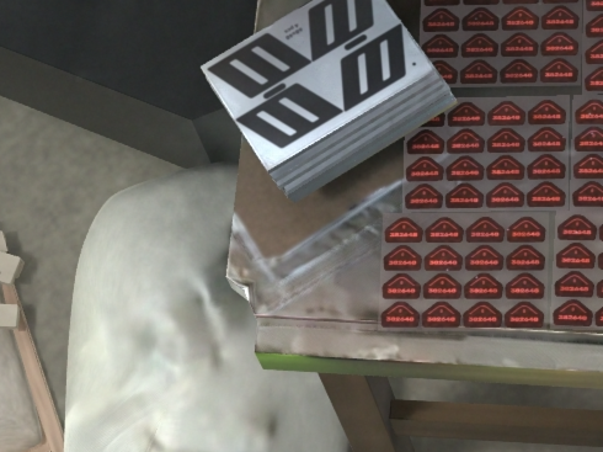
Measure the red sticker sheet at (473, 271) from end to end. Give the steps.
True span ≈ 16.2 cm
Endpoints: (380, 271), (547, 271)
Span in pixels = 547 - 380 = 167 px
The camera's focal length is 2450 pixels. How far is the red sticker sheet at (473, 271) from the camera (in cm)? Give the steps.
Distance = focal length · true span / span in pixels = 2450 · 16.2 / 167 = 237.7 cm
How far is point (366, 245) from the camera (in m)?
2.41
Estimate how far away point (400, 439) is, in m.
3.03
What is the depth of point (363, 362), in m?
2.39
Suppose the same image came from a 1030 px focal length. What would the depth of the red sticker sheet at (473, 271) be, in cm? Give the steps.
Distance = focal length · true span / span in pixels = 1030 · 16.2 / 167 = 99.9 cm
